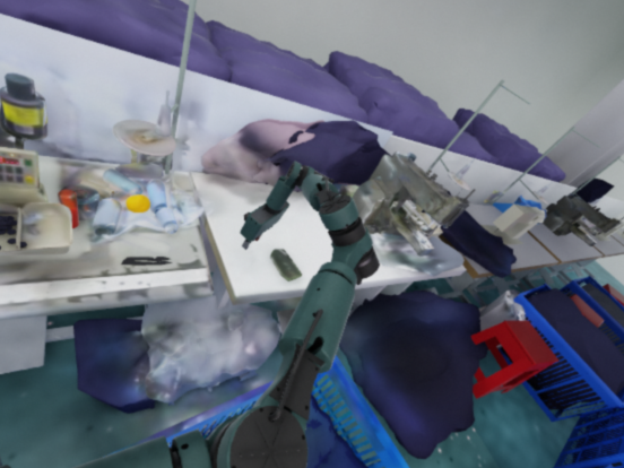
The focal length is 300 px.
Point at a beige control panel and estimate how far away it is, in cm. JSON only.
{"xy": [8, 175], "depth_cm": 62.9}
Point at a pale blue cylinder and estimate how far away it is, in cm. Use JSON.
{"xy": [104, 210], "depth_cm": 81.3}
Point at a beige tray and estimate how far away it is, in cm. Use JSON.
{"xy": [54, 239], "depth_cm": 67.3}
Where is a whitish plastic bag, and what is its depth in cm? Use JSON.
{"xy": [200, 343], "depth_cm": 117.0}
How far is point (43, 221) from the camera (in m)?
0.691
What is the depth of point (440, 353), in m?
1.619
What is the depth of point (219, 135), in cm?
111.5
